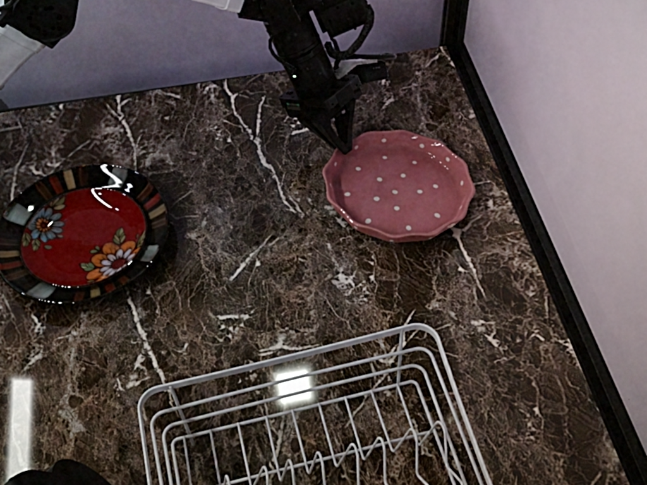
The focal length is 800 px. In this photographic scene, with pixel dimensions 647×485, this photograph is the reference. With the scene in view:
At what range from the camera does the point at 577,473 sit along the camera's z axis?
33.11 inches

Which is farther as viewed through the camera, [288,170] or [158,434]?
[288,170]

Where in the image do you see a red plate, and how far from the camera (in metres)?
(71, 257), 1.006 metres

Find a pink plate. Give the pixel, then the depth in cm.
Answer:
(365,186), 105.6 cm

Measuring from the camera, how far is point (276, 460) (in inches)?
32.70

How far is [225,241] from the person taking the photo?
3.394 feet

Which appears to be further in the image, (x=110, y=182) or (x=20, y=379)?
(x=110, y=182)

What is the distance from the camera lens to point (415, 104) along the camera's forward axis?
3.848 ft

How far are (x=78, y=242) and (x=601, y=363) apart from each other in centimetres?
66.1

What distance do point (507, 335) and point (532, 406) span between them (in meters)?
0.092

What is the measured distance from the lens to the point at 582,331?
96.7 centimetres

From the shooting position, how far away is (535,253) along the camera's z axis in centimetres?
103.6

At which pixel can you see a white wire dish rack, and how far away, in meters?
(191, 379), 0.788 meters

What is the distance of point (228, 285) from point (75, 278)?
188mm

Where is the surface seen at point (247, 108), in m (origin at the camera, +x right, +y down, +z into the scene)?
(-0.112, -0.197, 1.178)

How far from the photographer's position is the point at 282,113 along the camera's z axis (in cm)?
117.0

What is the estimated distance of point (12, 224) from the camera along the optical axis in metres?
1.033

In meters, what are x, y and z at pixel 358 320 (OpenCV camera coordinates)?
(0.042, 0.094, 0.959)

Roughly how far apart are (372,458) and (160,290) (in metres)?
0.337

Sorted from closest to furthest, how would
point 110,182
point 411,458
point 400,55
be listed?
point 411,458 < point 110,182 < point 400,55
